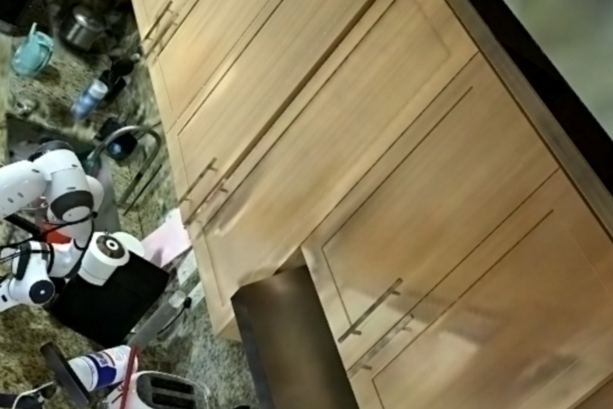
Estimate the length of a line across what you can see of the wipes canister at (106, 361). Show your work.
Real span: about 10.4 cm
Edges: (102, 350), (113, 382)
Span in pixels = sqrt((113 - 102)^2 + (382 - 350)^2) = 34 px
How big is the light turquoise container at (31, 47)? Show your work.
Real span: about 19.0 cm
Edges: (21, 74), (45, 34)
Span in pixels = sqrt((45 - 21)^2 + (74 - 34)^2) = 47 px
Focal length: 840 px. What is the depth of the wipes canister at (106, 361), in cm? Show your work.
Depth = focal length * real span / span in pixels = 840 * 10.4 / 34 = 256.9 cm
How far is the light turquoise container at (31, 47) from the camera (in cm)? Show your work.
Depth = focal length * real span / span in pixels = 840 * 19.0 / 47 = 339.6 cm
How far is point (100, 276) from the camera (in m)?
2.58
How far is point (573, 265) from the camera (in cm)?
148.3
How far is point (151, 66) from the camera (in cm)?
293.1
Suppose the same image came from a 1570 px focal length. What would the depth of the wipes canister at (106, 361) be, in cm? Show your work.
Depth = focal length * real span / span in pixels = 1570 * 10.4 / 34 = 480.2 cm
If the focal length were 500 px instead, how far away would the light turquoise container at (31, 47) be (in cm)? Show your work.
Depth = focal length * real span / span in pixels = 500 * 19.0 / 47 = 202.1 cm
